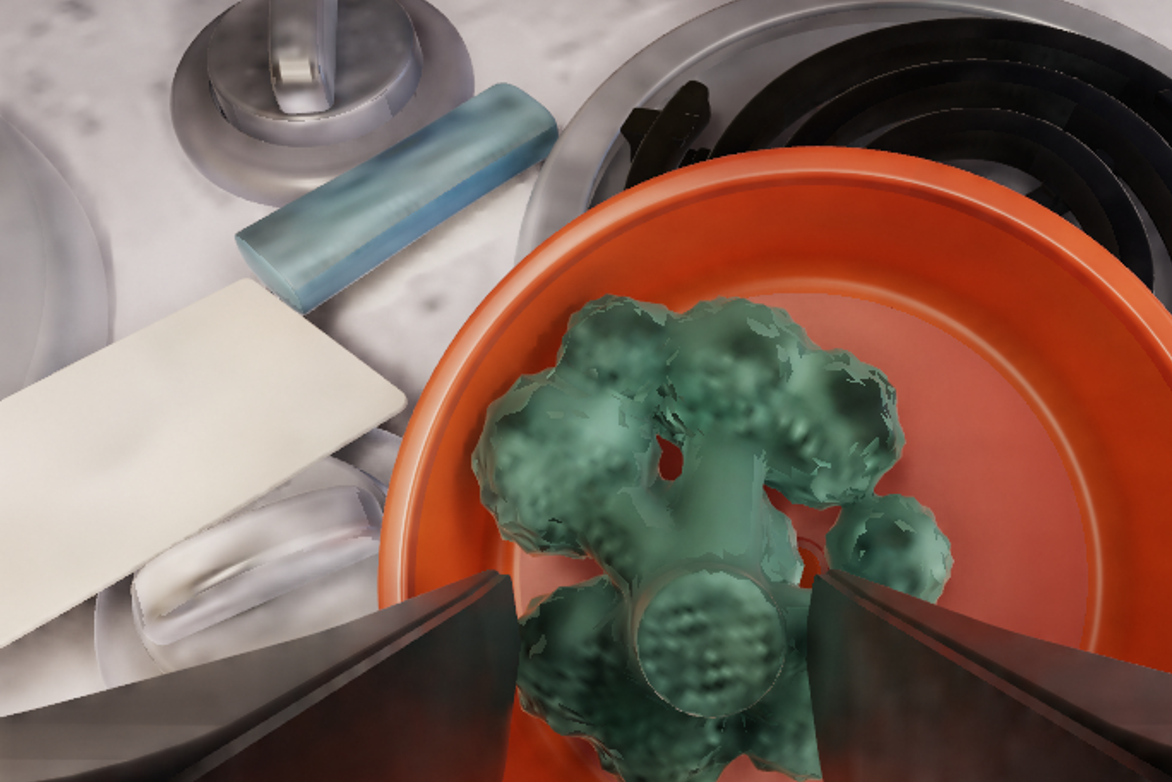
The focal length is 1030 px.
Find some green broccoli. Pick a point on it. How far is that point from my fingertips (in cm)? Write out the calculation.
Where the fingertips would meet: at (662, 604), depth: about 10.6 cm
Green broccoli: at (687, 575), depth: about 9.8 cm
Forward = object depth - fingertip depth = 9.8 - 10.6 = -0.8 cm
Right of the fingertips: about 0.2 cm
Down from the fingertips: about -0.4 cm
Straight-line distance = sqrt(forward^2 + right^2 + down^2) = sqrt((-0.8)^2 + 0.2^2 + (-0.4)^2) = 0.9 cm
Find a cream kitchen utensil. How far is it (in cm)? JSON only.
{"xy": [79, 518], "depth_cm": 13.6}
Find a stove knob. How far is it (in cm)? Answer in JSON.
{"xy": [281, 62], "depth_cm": 16.8}
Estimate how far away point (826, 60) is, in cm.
16.9
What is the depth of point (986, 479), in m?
0.13
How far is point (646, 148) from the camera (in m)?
0.16
